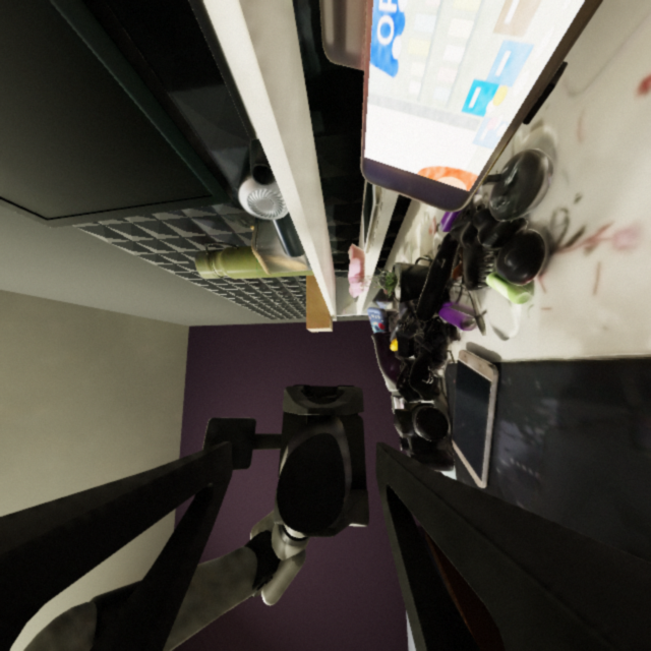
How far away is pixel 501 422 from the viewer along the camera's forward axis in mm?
224

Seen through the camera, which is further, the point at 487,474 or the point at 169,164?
the point at 487,474

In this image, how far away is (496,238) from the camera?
0.201m

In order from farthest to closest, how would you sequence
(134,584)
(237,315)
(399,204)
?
(237,315) > (399,204) > (134,584)

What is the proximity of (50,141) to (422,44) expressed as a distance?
12.28 inches

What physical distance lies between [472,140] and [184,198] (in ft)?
1.005

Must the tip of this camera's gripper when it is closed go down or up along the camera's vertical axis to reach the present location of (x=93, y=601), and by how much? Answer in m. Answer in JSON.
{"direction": "down", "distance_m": 0.294}

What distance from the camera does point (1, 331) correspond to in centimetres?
109.9

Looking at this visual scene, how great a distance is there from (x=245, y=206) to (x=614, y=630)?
0.946 ft

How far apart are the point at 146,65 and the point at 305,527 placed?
0.307 meters

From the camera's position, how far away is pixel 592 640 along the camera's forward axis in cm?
1.9

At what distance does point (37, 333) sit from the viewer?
122.5 cm

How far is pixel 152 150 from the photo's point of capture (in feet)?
0.687

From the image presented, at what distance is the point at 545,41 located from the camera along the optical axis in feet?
0.237

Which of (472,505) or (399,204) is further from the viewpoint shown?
(399,204)

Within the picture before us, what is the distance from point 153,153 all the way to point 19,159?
126 mm

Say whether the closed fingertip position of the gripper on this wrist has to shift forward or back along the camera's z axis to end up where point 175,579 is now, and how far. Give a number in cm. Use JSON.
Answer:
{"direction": "back", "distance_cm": 3.2}

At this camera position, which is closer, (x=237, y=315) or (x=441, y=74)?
(x=441, y=74)

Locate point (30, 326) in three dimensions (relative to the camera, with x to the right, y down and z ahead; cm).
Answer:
(-163.3, 0.3, 119.8)

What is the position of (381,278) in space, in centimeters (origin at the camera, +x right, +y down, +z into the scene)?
(10.9, -9.2, 42.0)

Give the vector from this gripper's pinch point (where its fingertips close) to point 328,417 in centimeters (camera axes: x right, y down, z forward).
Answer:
(1.0, -0.2, 3.4)

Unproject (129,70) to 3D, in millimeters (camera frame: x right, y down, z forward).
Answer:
(-136, -177, 151)

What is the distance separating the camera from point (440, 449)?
0.356 meters

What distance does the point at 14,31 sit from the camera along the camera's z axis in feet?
0.434

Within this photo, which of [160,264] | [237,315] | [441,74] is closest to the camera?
[441,74]

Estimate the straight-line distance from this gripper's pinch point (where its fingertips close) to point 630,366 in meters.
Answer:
0.184

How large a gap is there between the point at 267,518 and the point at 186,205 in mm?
570
